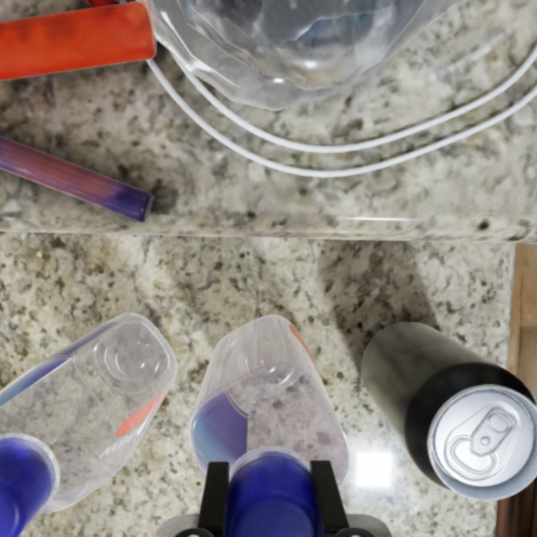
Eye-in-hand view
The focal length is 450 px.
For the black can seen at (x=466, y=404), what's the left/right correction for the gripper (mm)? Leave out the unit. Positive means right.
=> +91
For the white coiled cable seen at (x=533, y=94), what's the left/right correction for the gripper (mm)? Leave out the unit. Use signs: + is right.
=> +113
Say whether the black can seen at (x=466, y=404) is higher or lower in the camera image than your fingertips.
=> Higher
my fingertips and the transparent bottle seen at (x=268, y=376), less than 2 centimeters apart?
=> No
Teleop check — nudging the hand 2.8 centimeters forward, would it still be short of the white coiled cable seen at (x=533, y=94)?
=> Yes
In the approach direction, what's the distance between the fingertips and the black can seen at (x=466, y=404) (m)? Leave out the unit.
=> 0.048
